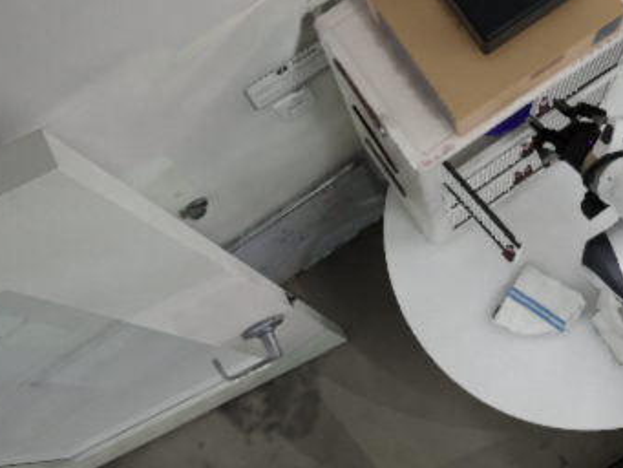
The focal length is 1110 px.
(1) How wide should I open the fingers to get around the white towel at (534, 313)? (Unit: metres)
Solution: 0.15 m
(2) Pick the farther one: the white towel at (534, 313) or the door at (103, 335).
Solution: The white towel
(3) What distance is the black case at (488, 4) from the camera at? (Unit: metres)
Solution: 1.57 m
